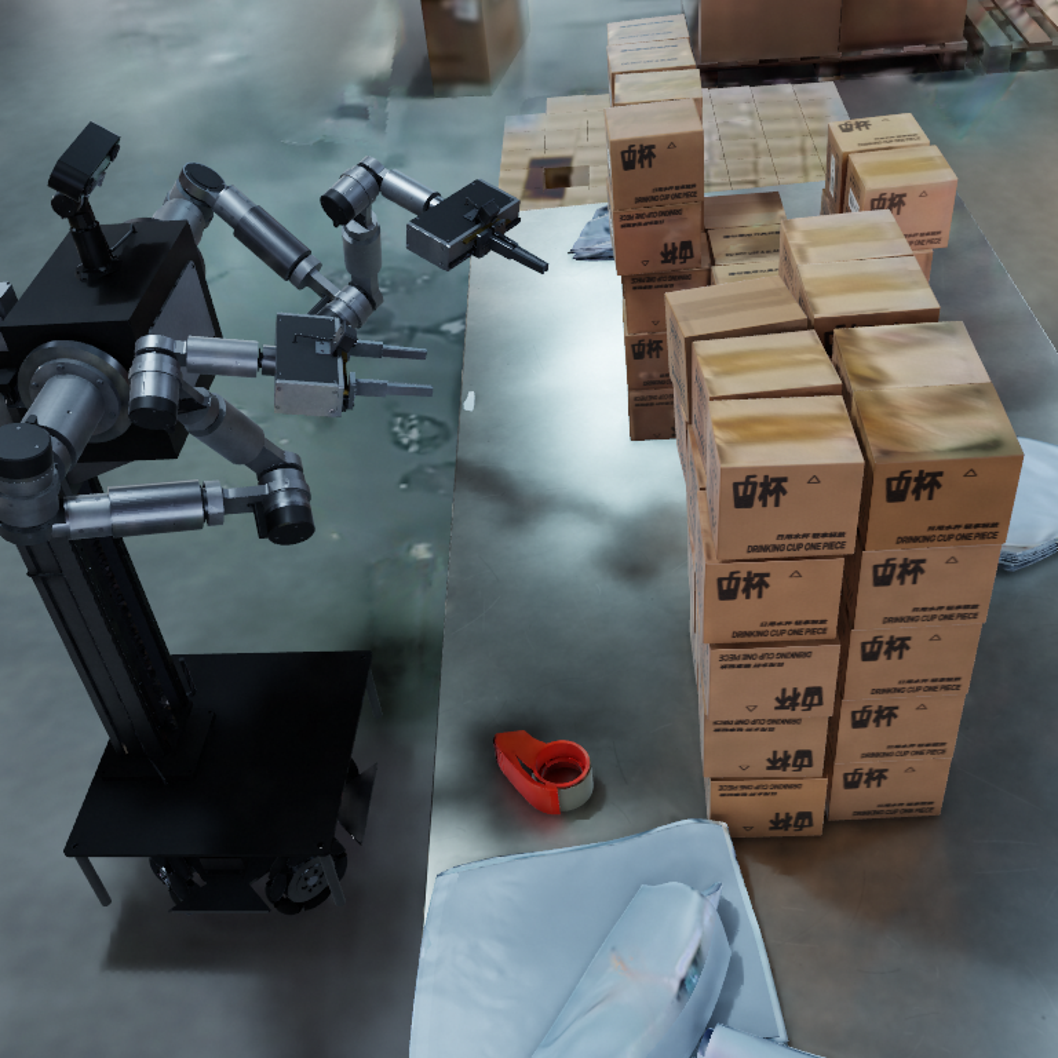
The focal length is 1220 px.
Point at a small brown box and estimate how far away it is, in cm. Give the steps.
Pixel: (649, 160)
Edges: (650, 103), (661, 205)
Size in the image = √((661 - 650)² + (205 - 103)²) = 103 px
True size ≈ 17.0 cm
Distance = focal length · true size / size in the image = 1220 · 17.0 / 103 = 201.4 cm
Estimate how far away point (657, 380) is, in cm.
221.0
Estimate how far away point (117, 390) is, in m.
1.61
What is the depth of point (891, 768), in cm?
155.0
